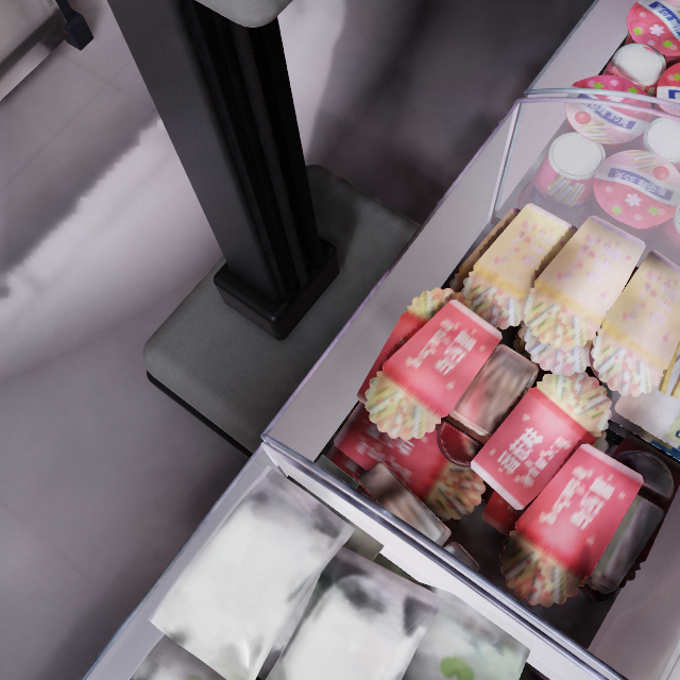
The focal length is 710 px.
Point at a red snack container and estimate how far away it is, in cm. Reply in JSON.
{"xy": [567, 514], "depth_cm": 48.0}
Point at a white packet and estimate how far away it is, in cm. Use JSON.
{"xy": [227, 596], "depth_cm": 42.2}
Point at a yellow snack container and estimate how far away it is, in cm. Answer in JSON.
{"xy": [625, 359], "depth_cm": 50.6}
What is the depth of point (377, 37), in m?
1.605
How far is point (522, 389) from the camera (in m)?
0.532
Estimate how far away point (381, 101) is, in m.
1.539
